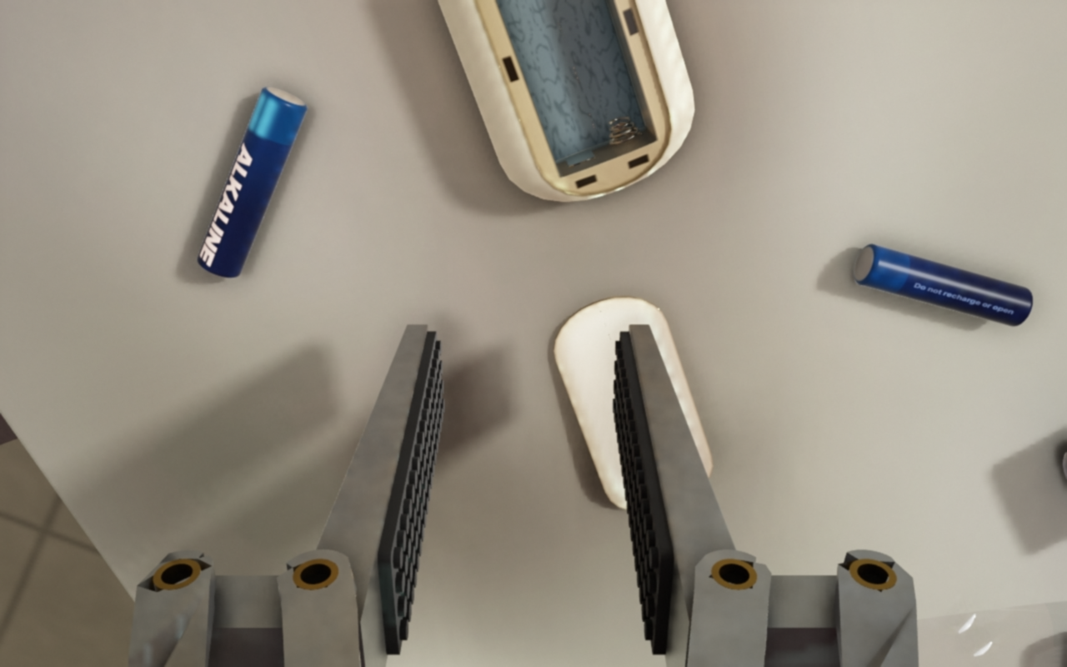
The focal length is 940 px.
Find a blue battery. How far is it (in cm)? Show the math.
Position in the image: (242, 196)
Opposite edges: (216, 275), (287, 92)
Span in the image = sqrt((287 - 216)**2 + (275 - 92)**2) = 196 px
Physical span ~ 4.4 cm
Distance = focal length * physical span / span in the image = 940 * 4.4 / 196 = 21.1 cm
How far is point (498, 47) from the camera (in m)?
0.188
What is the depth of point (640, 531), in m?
0.152
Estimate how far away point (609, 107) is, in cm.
20.7
